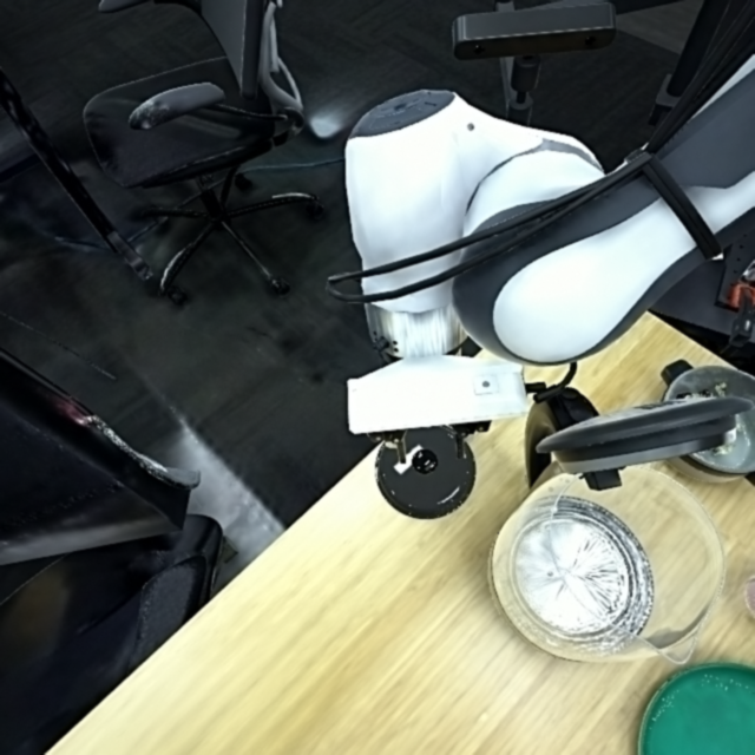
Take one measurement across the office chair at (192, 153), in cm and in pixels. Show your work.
Real size ≈ 57.5 cm
Endpoints: (105, 172), (299, 132)
Size in pixels = √((299 − 105)² + (172 − 132)²) = 198 px
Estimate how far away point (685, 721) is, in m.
0.479
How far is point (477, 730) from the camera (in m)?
0.494
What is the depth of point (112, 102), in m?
1.421
